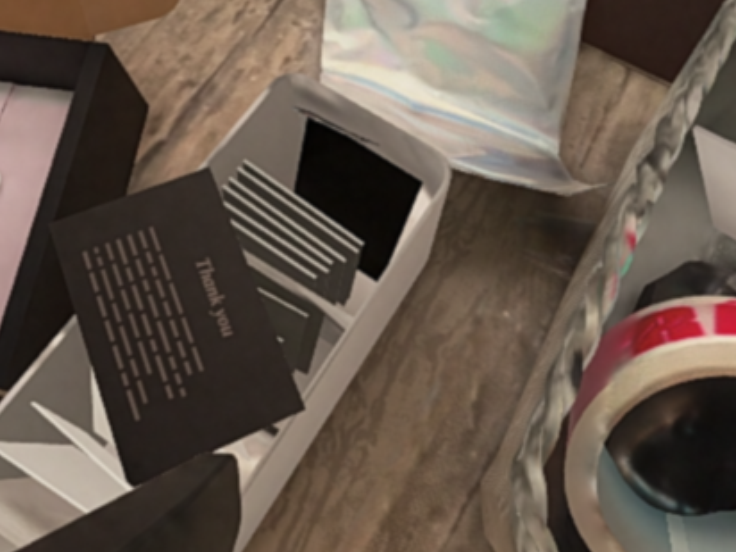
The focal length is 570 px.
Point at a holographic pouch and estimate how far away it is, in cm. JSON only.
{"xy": [447, 9], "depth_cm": 30.4}
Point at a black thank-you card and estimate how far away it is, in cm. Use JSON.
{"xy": [154, 263], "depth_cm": 18.4}
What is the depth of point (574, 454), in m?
0.190
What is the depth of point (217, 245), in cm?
18.8
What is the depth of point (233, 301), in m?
0.182
